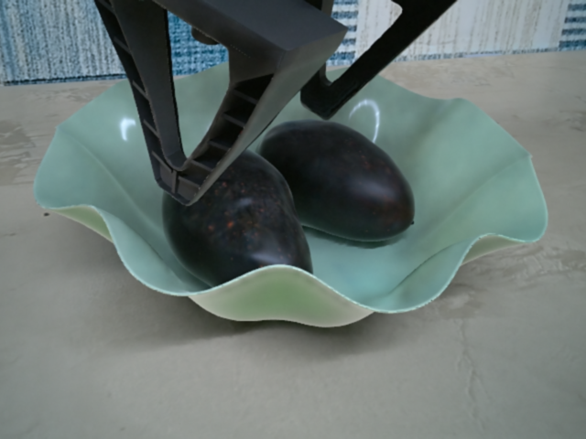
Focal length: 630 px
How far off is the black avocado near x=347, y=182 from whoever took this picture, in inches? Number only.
12.1
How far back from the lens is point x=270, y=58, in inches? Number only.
4.9
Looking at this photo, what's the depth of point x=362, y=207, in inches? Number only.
12.0
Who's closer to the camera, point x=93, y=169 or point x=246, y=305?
point x=246, y=305
